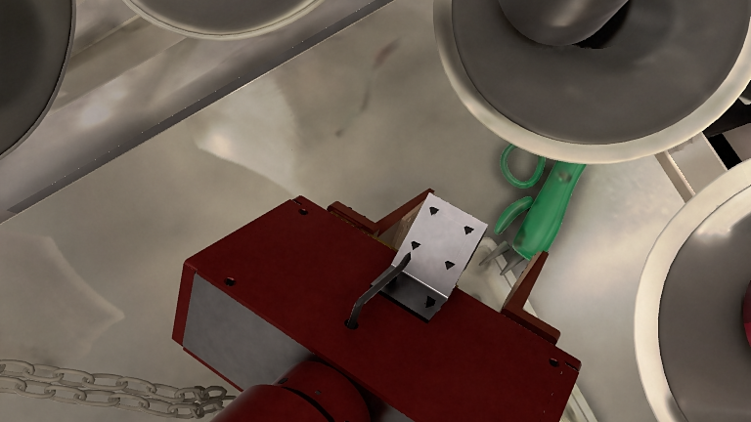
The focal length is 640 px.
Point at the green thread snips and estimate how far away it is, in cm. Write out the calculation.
Pixel: (563, 177)
Edge pixels: (512, 204), (560, 228)
Apparent span = √((560 - 512)² + (228 - 204)²) = 54 px
True span ≈ 3.2 cm
Depth = focal length · true span / apparent span = 640 · 3.2 / 54 = 37.9 cm
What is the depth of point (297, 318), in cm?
22.6
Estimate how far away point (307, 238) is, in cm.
26.6
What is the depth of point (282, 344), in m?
0.22
